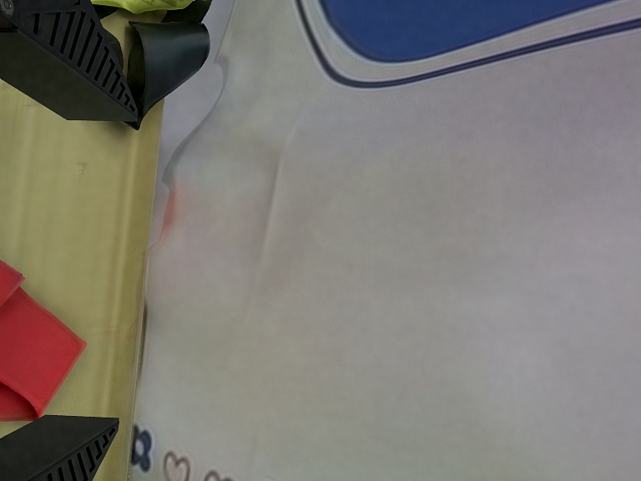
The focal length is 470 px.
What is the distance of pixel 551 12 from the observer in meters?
0.23

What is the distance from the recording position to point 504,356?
0.19 metres

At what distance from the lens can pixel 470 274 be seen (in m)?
0.20

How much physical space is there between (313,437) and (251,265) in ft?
0.35

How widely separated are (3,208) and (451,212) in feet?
0.88

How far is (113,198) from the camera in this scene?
34.8 cm

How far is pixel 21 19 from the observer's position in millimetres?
113

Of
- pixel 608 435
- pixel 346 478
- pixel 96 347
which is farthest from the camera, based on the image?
pixel 96 347

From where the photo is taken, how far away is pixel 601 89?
203 millimetres

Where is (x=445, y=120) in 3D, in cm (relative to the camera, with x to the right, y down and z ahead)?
(6.4, -6.2, 24.3)

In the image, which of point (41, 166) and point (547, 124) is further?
point (41, 166)

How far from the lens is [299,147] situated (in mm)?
297

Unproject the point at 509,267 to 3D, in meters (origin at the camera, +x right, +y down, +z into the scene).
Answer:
(0.077, 0.011, 0.192)

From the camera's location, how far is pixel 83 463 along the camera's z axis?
14.6cm

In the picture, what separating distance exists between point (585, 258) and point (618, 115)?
0.212 feet

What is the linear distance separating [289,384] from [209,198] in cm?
14.3

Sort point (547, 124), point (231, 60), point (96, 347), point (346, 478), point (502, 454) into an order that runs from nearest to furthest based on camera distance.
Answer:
point (502, 454), point (547, 124), point (346, 478), point (96, 347), point (231, 60)

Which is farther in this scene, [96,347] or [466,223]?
[96,347]

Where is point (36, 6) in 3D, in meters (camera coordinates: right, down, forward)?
(-0.072, -0.059, 0.119)

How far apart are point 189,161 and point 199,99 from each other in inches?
2.58

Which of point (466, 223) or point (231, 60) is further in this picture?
point (231, 60)

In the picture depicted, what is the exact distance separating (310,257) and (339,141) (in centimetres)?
7.2

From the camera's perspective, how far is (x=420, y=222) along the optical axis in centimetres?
22.9
